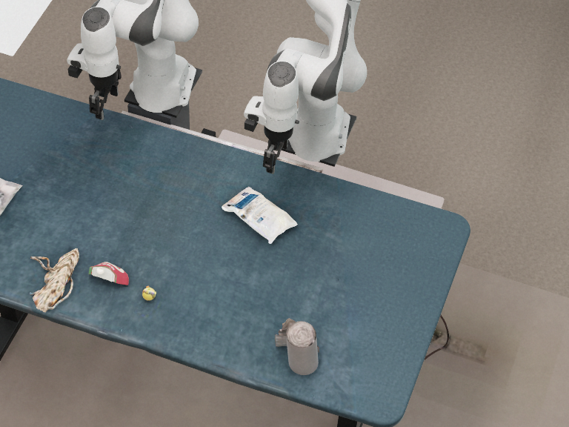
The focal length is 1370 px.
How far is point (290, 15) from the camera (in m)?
5.432
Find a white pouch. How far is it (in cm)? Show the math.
Location: (271, 216)
Edge pixels: (251, 227), (270, 201)
Size in pixels = sqrt((270 - 251)^2 + (227 - 201)^2) = 32 px
Actual size ≈ 9.4 cm
Distance from the camera = focal length * actual size / size in pixels = 1370 * 9.4 / 32 = 402.4 cm
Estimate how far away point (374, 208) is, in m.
3.917
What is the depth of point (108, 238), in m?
3.816
